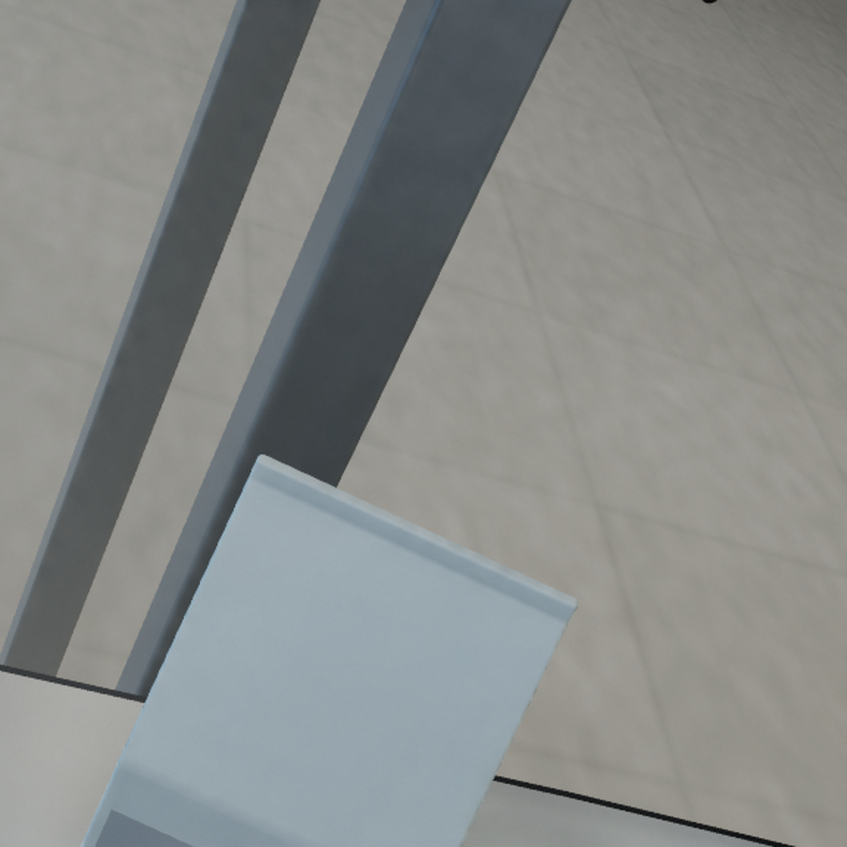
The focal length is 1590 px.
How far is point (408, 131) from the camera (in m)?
0.384
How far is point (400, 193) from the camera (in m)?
0.393
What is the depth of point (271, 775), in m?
0.177
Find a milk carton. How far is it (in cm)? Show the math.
Location: (283, 658)
Edges: (169, 648), (486, 795)
Span in the image = sqrt((486 - 169)**2 + (795 - 648)**2) = 349 px
Real span ~ 3.9 cm
Distance = focal length * real span / span in the image = 1590 * 3.9 / 349 = 17.8 cm
